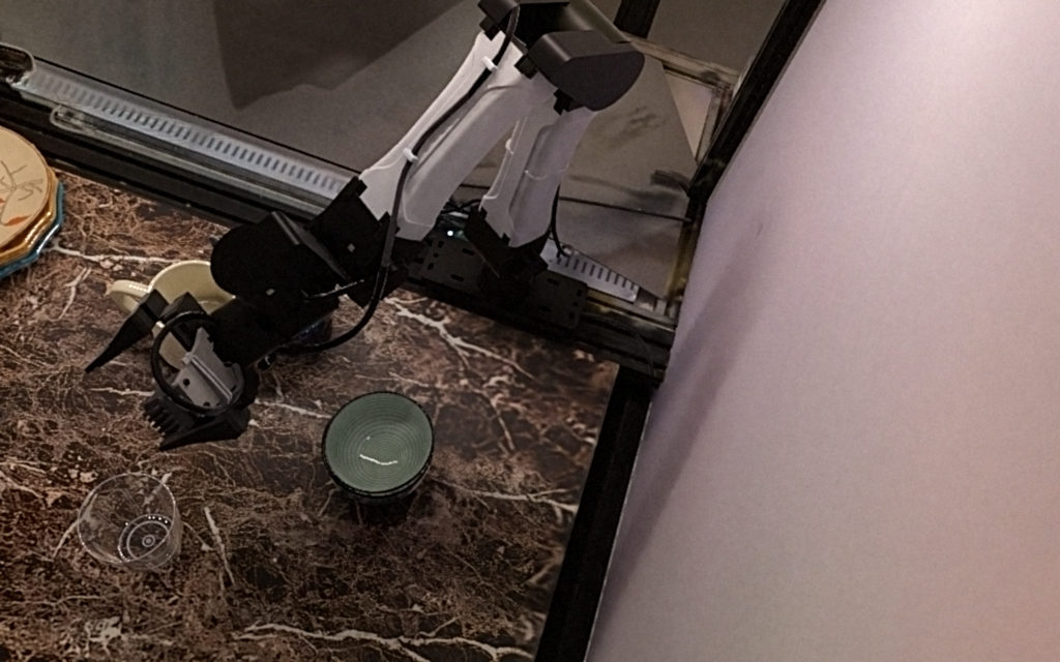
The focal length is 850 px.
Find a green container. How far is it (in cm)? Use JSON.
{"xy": [372, 461], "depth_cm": 90.3}
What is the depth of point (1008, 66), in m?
0.403
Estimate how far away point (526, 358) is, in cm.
102.2
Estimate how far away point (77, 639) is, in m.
0.806
